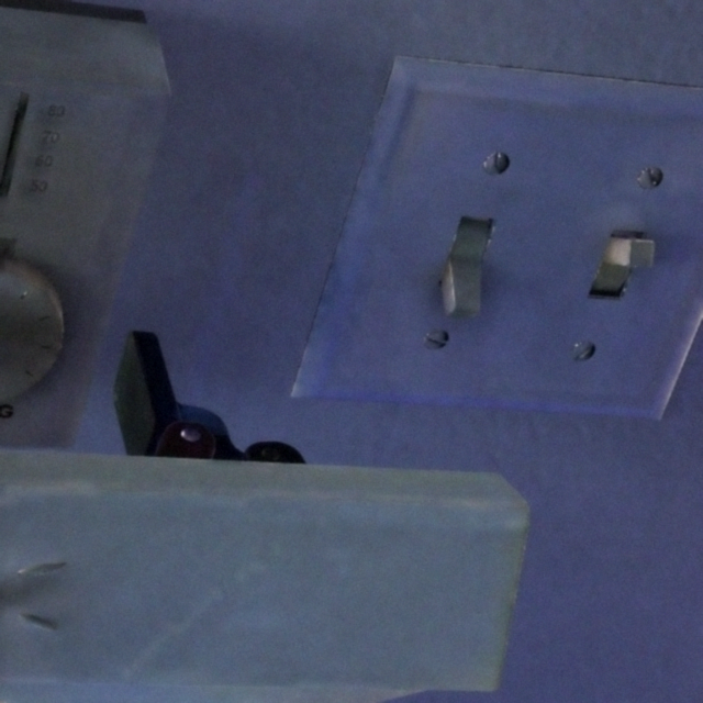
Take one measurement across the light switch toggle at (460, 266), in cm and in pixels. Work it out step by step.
True size ≈ 1.0 cm
Opposite edges: (444, 265), (481, 269)
Apparent size = √((481 − 444)² + (269 − 265)²) = 37 px
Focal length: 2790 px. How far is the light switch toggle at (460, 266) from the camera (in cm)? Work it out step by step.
Depth = focal length × true size / apparent size = 2790 × 1.0 / 37 = 75.4 cm
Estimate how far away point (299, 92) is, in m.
0.73
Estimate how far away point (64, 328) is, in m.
0.70
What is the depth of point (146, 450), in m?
0.66
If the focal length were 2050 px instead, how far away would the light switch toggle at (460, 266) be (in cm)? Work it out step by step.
Depth = focal length × true size / apparent size = 2050 × 1.0 / 37 = 55.4 cm
